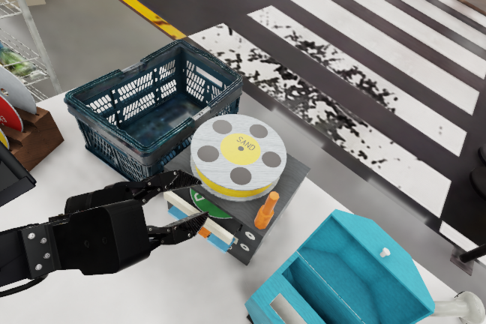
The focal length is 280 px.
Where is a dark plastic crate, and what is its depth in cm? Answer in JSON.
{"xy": [145, 131], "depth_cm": 70.3}
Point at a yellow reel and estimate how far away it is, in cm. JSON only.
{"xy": [259, 159], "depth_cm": 50.0}
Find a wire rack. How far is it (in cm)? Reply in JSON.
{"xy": [49, 70], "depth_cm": 111.9}
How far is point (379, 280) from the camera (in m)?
0.506
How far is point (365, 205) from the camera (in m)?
1.728
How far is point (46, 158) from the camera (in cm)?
60.2
